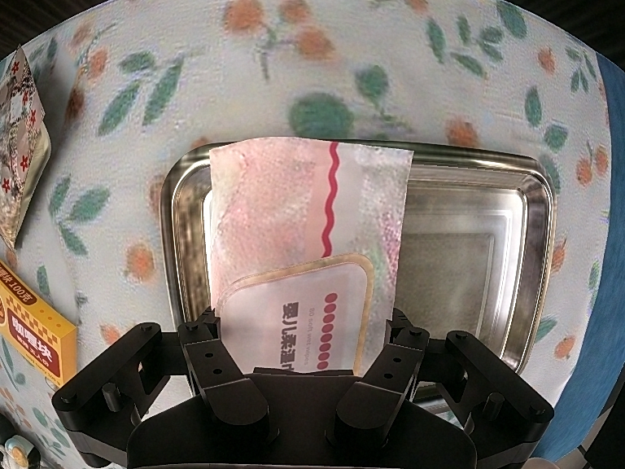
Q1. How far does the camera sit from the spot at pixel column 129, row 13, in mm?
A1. Around 128 mm

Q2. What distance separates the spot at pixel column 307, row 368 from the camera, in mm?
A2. Around 115 mm

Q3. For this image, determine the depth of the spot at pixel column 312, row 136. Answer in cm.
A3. Around 14.9 cm

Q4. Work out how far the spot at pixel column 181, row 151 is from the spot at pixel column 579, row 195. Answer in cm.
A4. Around 30.0 cm

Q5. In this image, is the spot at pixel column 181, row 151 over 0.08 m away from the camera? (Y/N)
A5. Y

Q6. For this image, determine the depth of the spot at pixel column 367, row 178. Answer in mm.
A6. Around 116 mm

